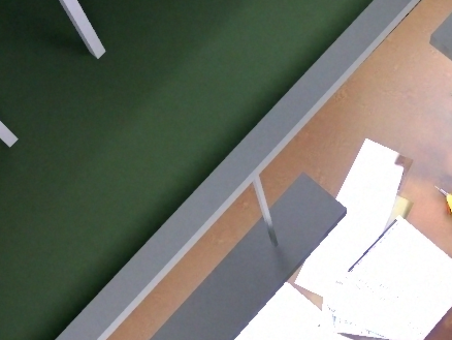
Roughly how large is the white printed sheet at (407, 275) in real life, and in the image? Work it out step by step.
Real size ≈ 24.7 cm
Edge pixels: (371, 245), (447, 309)
Size in the image = sqrt((447 - 371)^2 + (309 - 245)^2) = 99 px
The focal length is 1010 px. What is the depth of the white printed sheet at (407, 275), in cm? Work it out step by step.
Depth = focal length * real size / size in the image = 1010 * 24.7 / 99 = 252.0 cm
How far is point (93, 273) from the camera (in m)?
3.395
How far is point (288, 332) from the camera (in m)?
2.480
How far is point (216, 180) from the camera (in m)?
1.329
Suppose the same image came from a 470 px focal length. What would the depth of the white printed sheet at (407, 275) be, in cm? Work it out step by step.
Depth = focal length * real size / size in the image = 470 * 24.7 / 99 = 117.3 cm
